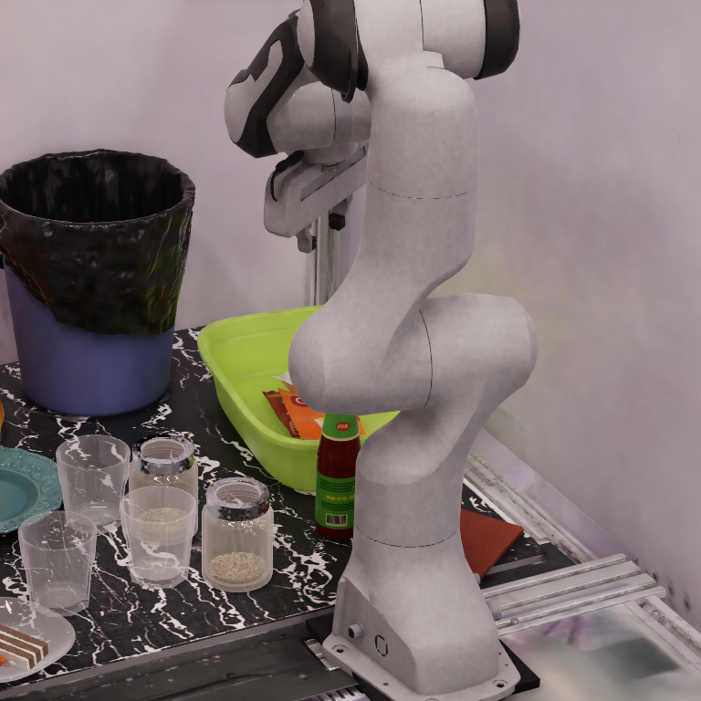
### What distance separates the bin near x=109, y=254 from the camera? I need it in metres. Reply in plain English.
Depth: 2.9m.

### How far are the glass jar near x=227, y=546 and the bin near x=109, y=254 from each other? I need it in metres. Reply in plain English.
0.4m

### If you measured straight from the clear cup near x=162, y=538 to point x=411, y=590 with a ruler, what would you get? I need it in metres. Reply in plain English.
Approximately 0.3m.

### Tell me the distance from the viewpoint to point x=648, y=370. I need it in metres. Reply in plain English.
Its depth is about 2.7m.

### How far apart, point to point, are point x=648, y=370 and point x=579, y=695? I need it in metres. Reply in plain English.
Around 0.4m.

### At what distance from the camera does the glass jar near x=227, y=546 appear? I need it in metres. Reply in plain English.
Estimated at 2.6m.

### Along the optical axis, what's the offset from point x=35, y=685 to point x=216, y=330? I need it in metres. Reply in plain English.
Point x=216, y=330 is farther by 0.6m.

